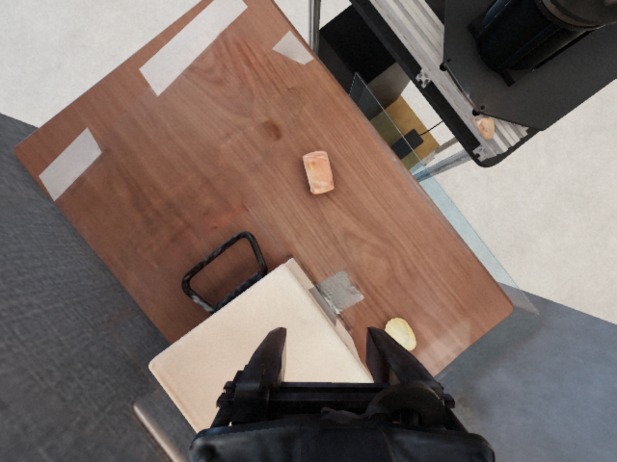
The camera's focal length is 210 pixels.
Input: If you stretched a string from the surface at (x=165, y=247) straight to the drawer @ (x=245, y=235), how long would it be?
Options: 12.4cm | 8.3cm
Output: 12.4cm
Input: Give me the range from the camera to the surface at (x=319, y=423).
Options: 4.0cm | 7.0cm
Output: 7.0cm
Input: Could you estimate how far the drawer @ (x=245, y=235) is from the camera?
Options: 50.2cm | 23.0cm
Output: 23.0cm
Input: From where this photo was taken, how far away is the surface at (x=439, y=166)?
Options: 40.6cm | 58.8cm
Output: 40.6cm
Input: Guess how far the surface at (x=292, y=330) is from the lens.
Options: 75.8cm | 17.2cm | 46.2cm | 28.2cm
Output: 17.2cm
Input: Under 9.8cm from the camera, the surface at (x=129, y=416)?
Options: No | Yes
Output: No
